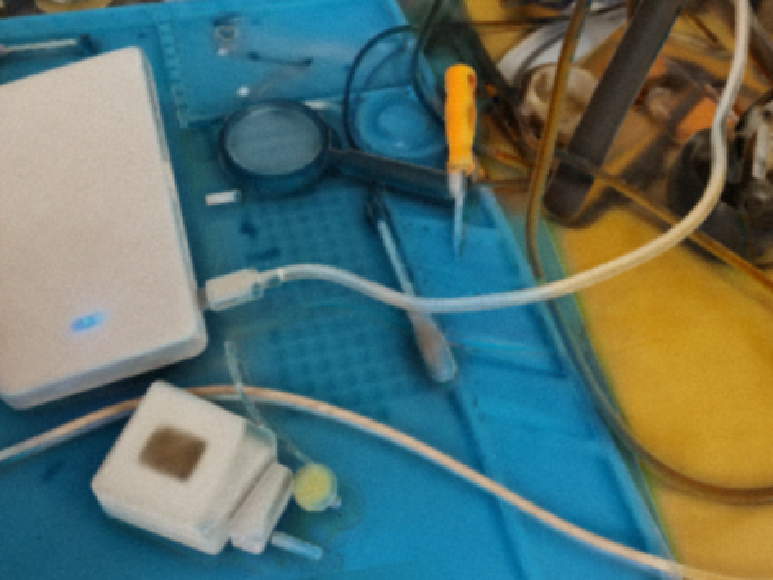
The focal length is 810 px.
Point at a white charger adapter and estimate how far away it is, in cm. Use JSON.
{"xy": [172, 453], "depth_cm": 26.4}
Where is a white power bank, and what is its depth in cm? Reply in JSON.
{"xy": [61, 228], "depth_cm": 32.3}
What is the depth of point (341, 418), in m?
0.301
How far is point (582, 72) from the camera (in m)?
0.417
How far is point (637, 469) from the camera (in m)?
0.295
